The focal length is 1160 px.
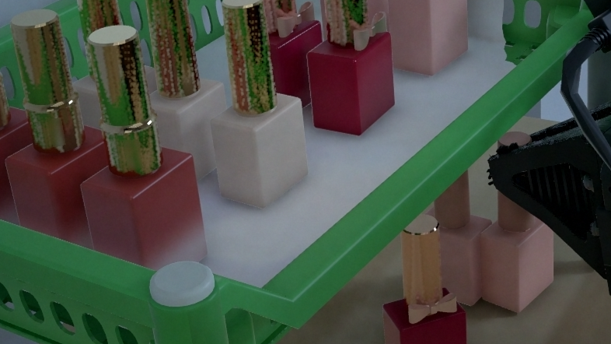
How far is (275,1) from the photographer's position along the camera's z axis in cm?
46.2

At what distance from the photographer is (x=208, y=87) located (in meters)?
0.435

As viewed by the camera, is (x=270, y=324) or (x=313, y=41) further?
(x=313, y=41)

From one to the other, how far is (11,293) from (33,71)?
6.9 centimetres

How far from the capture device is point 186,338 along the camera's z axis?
293 mm

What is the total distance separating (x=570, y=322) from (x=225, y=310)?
0.280m

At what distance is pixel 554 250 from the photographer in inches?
23.29

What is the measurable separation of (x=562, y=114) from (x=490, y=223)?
1.494 feet

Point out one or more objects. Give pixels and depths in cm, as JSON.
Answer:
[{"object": "dark red bottle", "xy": [347, 81], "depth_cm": 44.8}, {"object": "pale bottle", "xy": [260, 161], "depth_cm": 40.6}]

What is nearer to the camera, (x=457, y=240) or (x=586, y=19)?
(x=586, y=19)

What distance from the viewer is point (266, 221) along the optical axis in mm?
408

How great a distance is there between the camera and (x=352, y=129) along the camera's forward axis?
457 millimetres

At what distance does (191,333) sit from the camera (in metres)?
0.293

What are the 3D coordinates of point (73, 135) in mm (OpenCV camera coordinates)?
(-75, -12, 379)

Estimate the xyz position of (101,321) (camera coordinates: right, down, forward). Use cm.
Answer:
(-5.9, 4.3, 33.7)

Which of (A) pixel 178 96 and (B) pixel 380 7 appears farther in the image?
(B) pixel 380 7

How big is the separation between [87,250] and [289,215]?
0.350 ft

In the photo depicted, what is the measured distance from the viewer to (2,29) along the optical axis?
18.70 inches
